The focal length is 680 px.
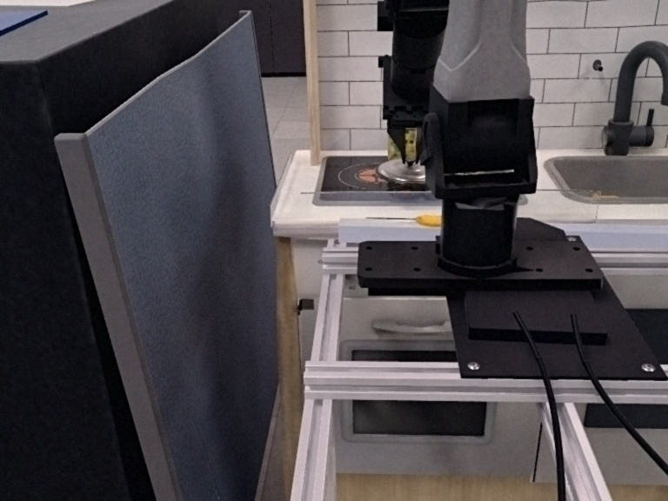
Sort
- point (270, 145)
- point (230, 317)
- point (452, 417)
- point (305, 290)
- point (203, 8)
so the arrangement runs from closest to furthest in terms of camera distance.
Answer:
point (305, 290) → point (452, 417) → point (230, 317) → point (203, 8) → point (270, 145)

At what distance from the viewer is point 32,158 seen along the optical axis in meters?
0.725

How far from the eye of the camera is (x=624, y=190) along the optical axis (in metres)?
1.040

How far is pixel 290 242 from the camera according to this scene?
882 millimetres

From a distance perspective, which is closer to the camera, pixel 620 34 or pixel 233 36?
pixel 620 34

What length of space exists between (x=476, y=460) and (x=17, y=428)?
644mm

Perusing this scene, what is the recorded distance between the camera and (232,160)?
4.333 feet

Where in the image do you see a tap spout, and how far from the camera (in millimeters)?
(644, 48), 939 millimeters

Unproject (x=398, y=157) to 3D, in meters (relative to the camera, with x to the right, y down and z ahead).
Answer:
(0.097, -0.138, 1.019)

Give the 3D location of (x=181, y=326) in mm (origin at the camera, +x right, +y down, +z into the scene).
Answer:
(-212, 106, 950)

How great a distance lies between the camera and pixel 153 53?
3.398 feet

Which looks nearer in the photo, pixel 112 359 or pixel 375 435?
pixel 112 359

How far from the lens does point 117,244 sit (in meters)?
0.751

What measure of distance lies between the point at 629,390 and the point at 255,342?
1.017m

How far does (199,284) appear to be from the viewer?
1049 mm

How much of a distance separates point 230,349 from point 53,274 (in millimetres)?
469

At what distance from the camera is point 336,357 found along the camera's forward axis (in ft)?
1.763

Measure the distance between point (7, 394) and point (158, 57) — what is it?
53.8 cm
